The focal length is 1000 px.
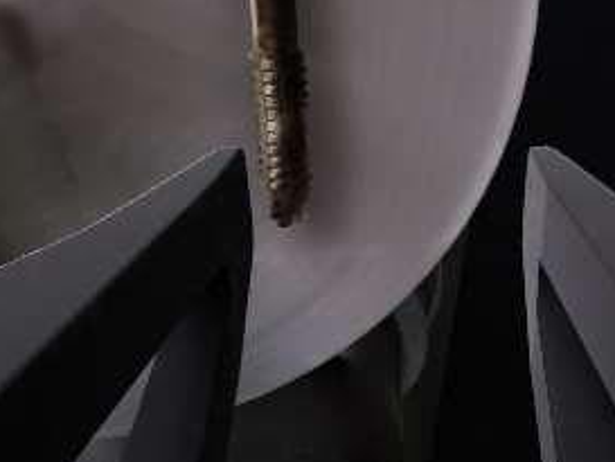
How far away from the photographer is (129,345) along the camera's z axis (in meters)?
0.078

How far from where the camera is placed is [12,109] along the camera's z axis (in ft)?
0.620

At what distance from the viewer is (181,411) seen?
4.09 inches

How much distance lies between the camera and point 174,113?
187 millimetres

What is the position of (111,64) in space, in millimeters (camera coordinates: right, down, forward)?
(-35, -30, 181)

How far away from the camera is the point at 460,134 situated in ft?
0.605

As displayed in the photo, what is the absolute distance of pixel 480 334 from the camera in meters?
0.747

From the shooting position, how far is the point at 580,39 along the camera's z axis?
588mm

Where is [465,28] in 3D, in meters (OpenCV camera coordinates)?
(0.028, -0.036, 0.171)

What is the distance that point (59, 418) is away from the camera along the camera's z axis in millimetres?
66

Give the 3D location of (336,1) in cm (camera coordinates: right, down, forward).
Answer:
(0.5, -4.0, 17.0)

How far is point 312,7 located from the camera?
171 millimetres
